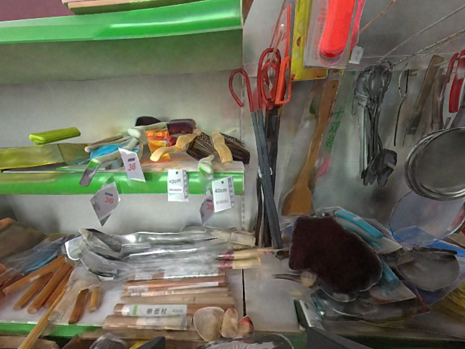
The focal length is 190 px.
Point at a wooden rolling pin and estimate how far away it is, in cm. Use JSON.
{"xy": [225, 285], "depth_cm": 50.9}
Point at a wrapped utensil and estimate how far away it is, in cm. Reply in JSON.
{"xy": [114, 247], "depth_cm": 49.7}
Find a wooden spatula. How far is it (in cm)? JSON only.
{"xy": [300, 163], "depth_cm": 54.4}
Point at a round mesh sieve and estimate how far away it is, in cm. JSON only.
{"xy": [441, 157], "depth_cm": 42.2}
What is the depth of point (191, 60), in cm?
44.5
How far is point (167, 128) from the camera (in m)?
0.43
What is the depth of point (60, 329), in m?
0.45
